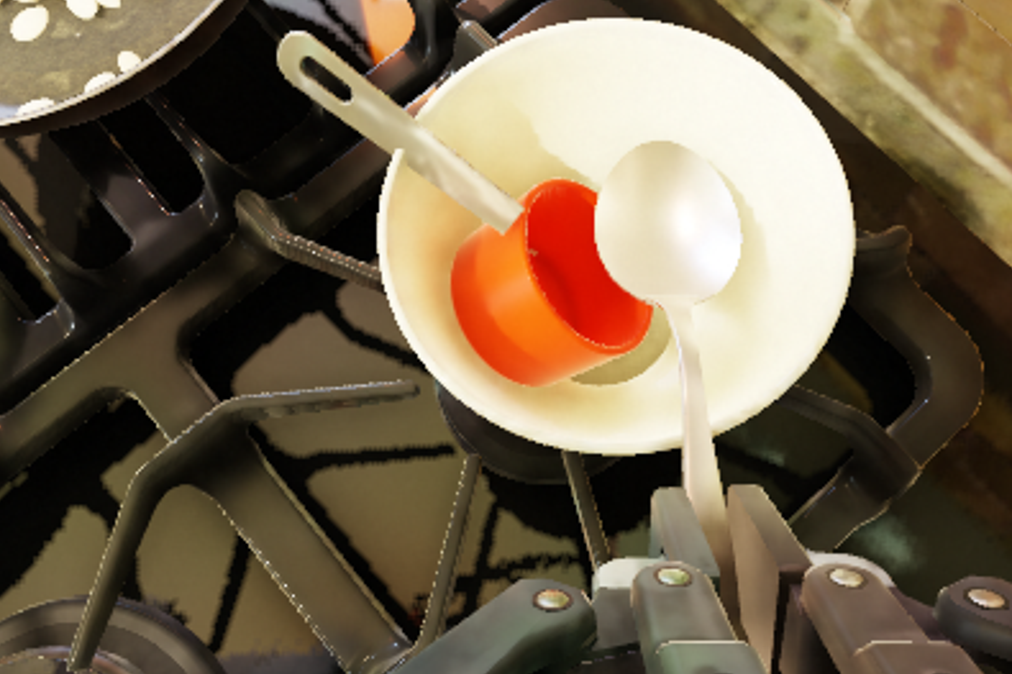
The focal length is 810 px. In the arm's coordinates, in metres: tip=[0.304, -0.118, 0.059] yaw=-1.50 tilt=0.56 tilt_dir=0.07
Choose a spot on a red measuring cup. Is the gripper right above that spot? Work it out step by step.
Red measuring cup: pixel (559, 290)
Where the gripper would land: (635, 567)
Error right in the image ≈ -0.028 m
Error up in the image ≈ 0.083 m
Image right, in the arm's axes = (cos(yaw), sin(yaw)) = (cos(-1.50), sin(-1.50)) = (0.071, -0.997)
Image up, in the arm's axes = (-sin(yaw), cos(yaw)) = (0.997, 0.071)
Move = error right * image right + error up * image up = -0.028 * (0.071, -0.997) + 0.083 * (0.997, 0.071) = (0.081, 0.034) m
Target = tip + move = (0.304, -0.118) + (0.081, 0.034) = (0.385, -0.084) m
Length of the move = sqrt(0.081^2 + 0.034^2) = 0.088 m
Lined up (within 0.02 m)? 0.088 >= 0.02, so no
